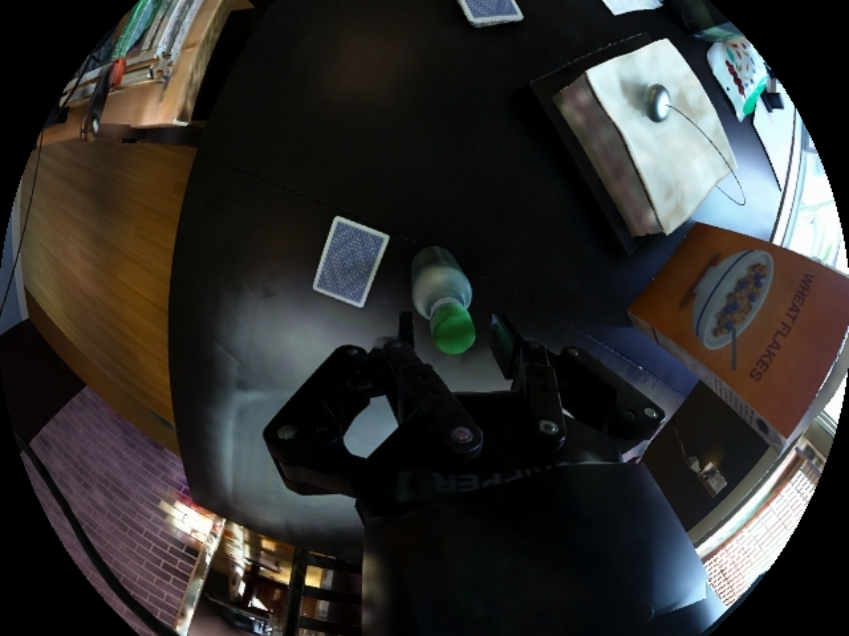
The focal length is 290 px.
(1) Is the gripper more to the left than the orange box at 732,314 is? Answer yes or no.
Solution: Yes.
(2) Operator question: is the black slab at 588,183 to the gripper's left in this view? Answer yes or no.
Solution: No.
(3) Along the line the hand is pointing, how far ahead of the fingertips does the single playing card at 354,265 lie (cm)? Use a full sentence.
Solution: Looking down the gripper's axis, the fingertips are behind the single playing card at 354,265 by 15.7 centimetres.
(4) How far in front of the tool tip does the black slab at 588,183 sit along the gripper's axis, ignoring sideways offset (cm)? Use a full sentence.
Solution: Looking down the gripper's axis, the fingertips are behind the black slab at 588,183 by 12.1 centimetres.
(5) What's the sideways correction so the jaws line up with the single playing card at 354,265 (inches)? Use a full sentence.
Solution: For the fingers to line up with the single playing card at 354,265, the hand should shift 3.3 inches left.
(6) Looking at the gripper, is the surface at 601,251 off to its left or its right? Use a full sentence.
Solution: To line up with the surface at 601,251, the gripper must shift right.
